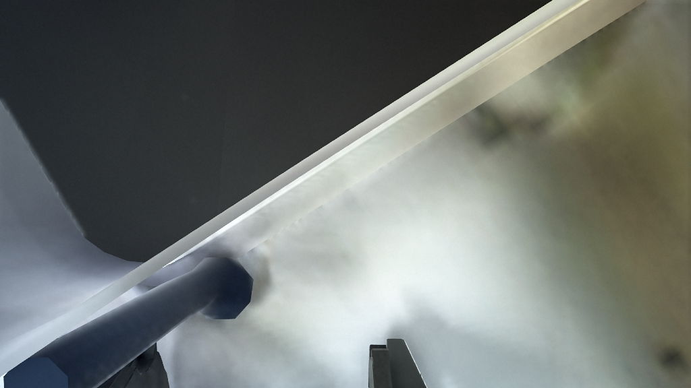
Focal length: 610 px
**Question:** What's the depth to pixel (65, 212)? Round it. Tell me briefly.
**Answer:** Roughly 10 cm.

**Question:** Distance of pixel (312, 226) relative to pixel (65, 212)? Round it. Tell me briefly.
**Answer:** Approximately 4 cm.

**Question:** Tell me the distance between the camera and pixel (541, 361). Round it. Tell me briefly.
**Answer:** 11 cm, roughly.

**Question:** Please report the distance between the lens and pixel (235, 87). Round it. Tell me briefly.
**Answer:** About 10 cm from the camera.

**Question:** Taking 19 cm as the threshold, is pixel (262, 355) beyond it from the camera?
**Answer:** No

